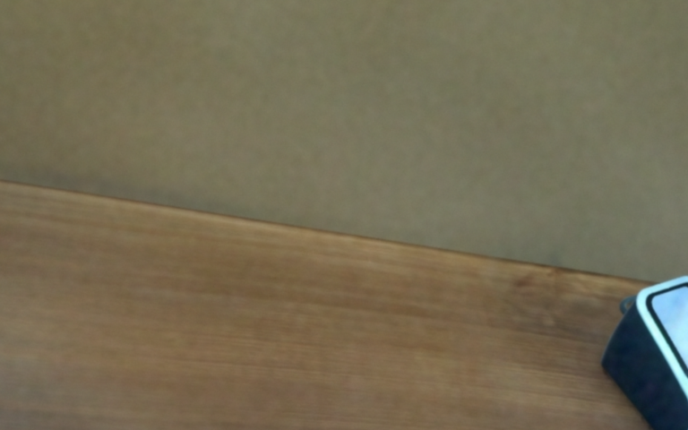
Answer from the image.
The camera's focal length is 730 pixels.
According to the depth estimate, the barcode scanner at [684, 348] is 62.5 centimetres from the camera.
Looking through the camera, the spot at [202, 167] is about 67.4 centimetres away.
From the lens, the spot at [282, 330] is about 60.7 centimetres away.
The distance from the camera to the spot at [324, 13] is 57.5 centimetres.
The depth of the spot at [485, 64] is 60.4 centimetres.
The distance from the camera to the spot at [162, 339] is 57.4 centimetres.
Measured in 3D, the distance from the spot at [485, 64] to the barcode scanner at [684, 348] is 30.1 centimetres.
